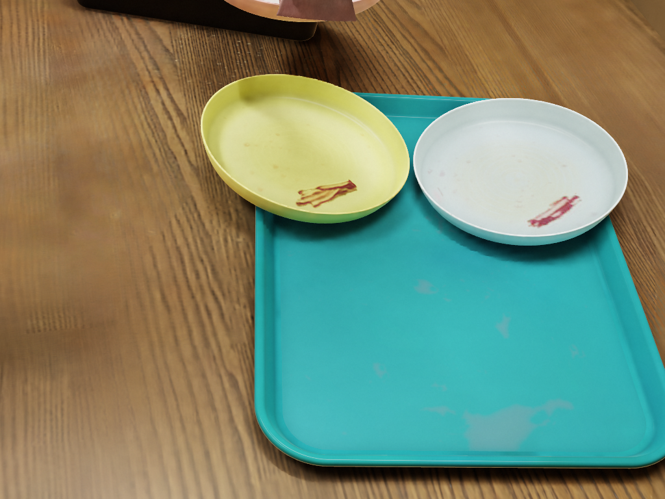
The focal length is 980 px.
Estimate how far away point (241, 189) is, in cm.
78.2
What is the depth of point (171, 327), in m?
0.727
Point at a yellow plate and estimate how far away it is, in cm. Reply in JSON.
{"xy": [265, 155], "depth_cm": 84.2}
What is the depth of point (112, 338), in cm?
71.4
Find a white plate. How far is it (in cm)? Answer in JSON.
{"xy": [582, 177], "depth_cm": 86.2}
